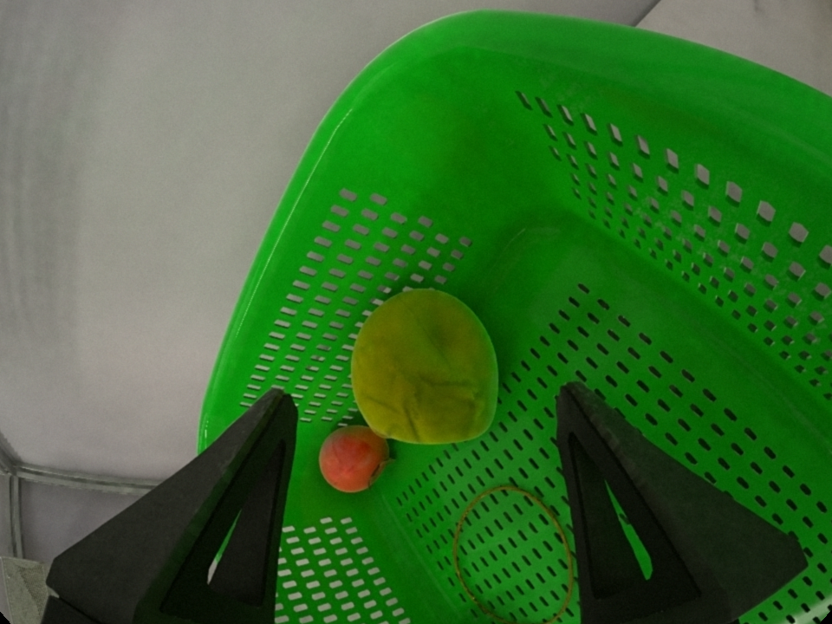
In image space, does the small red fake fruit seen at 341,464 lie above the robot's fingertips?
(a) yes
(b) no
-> b
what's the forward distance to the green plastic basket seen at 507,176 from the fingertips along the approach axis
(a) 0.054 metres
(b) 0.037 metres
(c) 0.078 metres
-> c
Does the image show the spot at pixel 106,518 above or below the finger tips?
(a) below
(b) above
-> a
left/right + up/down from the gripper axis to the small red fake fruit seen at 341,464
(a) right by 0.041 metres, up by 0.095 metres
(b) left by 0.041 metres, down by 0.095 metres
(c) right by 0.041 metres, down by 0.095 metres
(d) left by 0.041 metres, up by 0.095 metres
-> b
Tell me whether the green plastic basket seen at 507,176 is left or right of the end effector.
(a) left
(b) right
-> b
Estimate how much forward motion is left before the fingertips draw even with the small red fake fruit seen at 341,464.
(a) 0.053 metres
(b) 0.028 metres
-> b
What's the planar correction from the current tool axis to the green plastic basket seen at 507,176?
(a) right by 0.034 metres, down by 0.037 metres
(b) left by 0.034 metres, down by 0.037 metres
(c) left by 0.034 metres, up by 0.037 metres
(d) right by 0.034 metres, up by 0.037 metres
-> d
